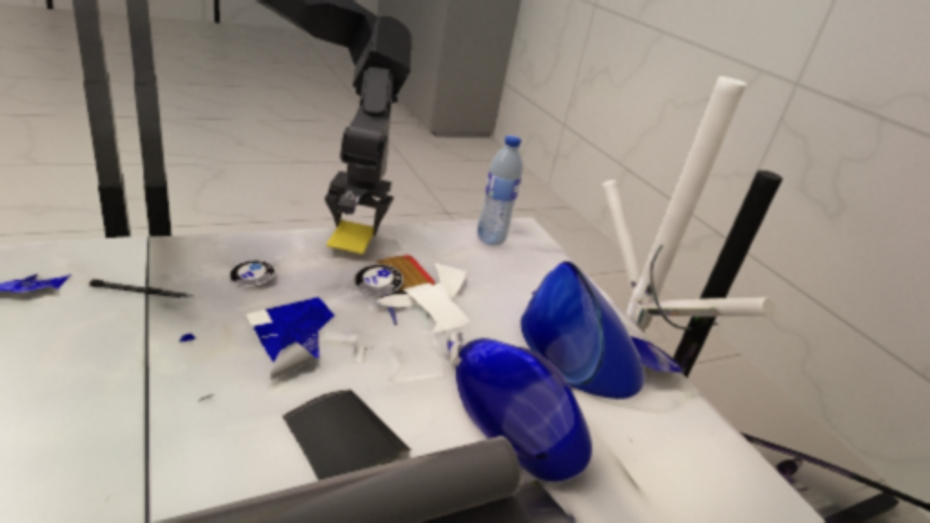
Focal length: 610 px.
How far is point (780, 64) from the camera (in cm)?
209.5
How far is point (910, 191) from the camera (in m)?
1.758
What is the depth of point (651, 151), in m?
2.682
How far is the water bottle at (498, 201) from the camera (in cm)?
123.8
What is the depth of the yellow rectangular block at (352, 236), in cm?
112.6
